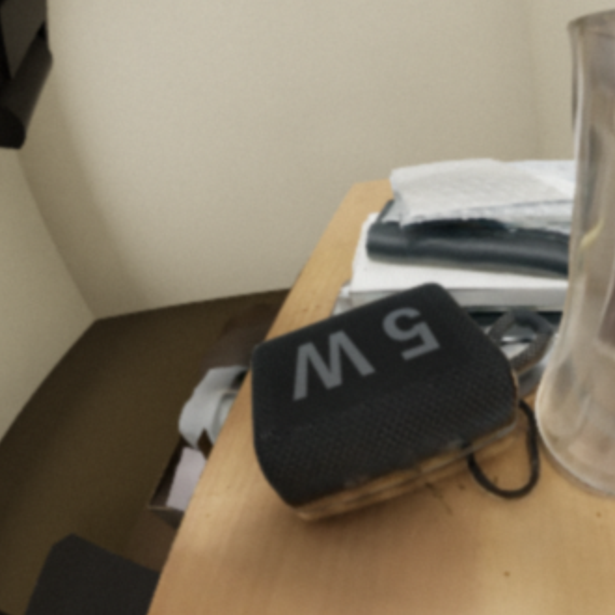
Along the viewing direction, how far away is the plastic bag at (563, 213)? [millimetres]

approx. 149 millimeters

Give an estimate of the distance between the plastic bag at (563, 213) and the black speaker at (418, 360). [millimetres]

approx. 121 millimeters

how far is it point (563, 77) to point (416, 608)
[millimetres]

approx. 1224 millimeters

Looking at this photo, what's the depth of the black speaker at (418, 360)? [millimetres]

approx. 112 millimeters

Give the depth of point (60, 509) relative to the camera. [millimetres]

approx. 1033 millimeters

Depth estimate for point (563, 77), please. [millimetres]

approx. 722 millimeters

Which one is deeper in the image, point (133, 580) or point (416, 608)?

point (133, 580)

Report the depth value at point (496, 494). [millimetres]

approx. 99 millimeters

